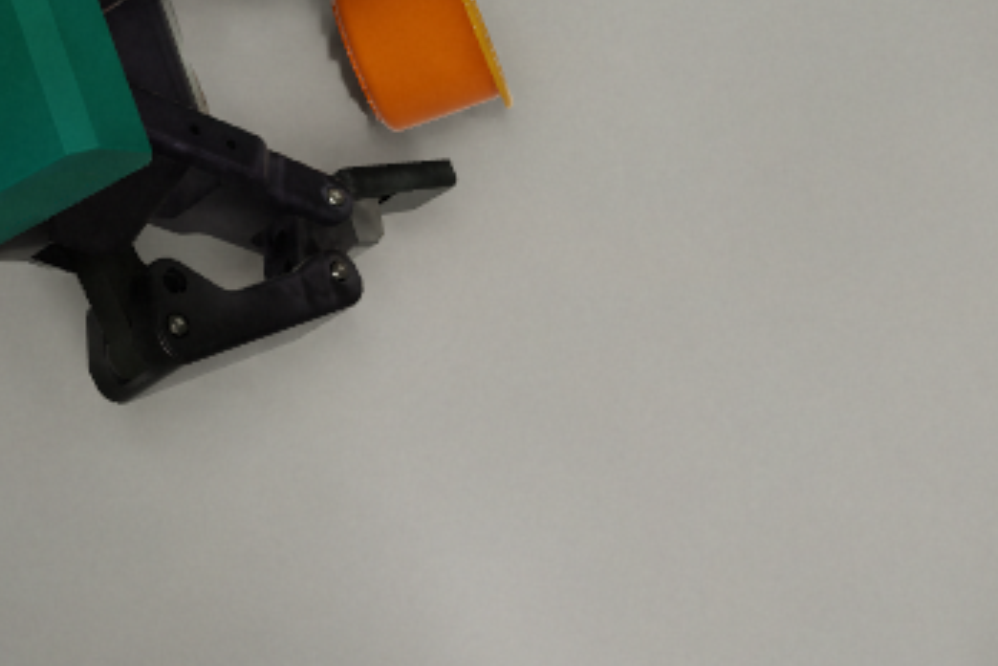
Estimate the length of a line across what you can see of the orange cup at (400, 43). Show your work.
Physical span ≈ 3.5 cm
Edges: (352, 63), (481, 12)
Span in the image = sqrt((481 - 352)^2 + (63 - 12)^2) = 139 px
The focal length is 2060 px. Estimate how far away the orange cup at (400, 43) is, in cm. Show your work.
Distance = focal length * physical span / span in the image = 2060 * 3.5 / 139 = 51.9 cm
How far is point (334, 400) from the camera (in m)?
0.536
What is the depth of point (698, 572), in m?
0.543
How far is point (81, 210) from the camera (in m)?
0.425
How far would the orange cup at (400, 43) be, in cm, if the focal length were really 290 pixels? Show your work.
Distance = focal length * physical span / span in the image = 290 * 3.5 / 139 = 7.3 cm
